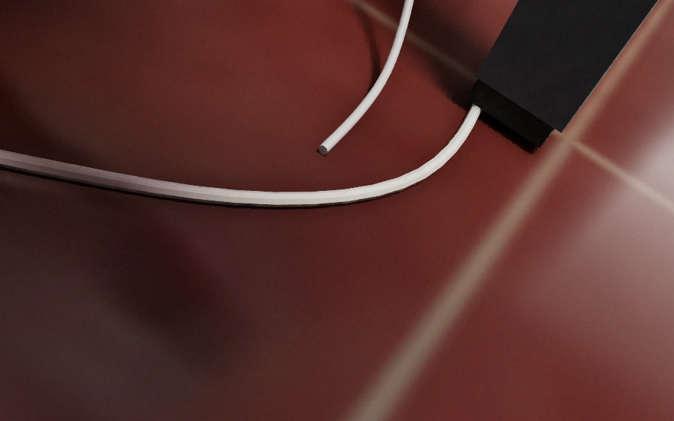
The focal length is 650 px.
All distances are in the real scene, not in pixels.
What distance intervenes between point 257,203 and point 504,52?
0.124 metres

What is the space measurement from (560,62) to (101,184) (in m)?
0.173

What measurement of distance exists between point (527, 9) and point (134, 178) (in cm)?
15.8

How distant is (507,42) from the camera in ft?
0.849

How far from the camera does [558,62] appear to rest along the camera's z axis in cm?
25.2

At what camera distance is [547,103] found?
0.860ft

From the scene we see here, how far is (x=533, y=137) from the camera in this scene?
0.901 feet

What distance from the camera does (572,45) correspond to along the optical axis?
0.806 feet

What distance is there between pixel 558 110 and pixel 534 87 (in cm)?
1.3

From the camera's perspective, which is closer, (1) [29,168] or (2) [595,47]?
(1) [29,168]

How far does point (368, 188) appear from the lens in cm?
22.4

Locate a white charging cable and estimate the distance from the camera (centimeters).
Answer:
[378, 89], 26.0 centimeters

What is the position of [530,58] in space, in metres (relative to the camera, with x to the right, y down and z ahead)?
(0.076, -0.060, 0.257)

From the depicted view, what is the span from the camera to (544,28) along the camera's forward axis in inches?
9.78

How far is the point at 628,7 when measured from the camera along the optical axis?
0.229 meters

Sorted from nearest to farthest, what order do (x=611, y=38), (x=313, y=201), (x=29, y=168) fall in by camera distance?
(x=29, y=168) < (x=313, y=201) < (x=611, y=38)

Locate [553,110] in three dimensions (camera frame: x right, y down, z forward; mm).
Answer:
(87, -40, 262)

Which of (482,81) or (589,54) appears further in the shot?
(482,81)
